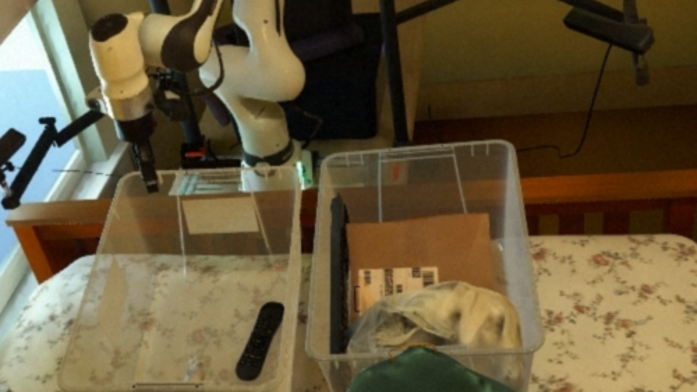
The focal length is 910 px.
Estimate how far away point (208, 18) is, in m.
1.664
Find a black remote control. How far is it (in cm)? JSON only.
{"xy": [264, 327], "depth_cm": 187.7}
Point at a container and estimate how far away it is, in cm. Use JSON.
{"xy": [166, 269], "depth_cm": 206.7}
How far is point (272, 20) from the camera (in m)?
1.977
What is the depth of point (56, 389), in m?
1.861
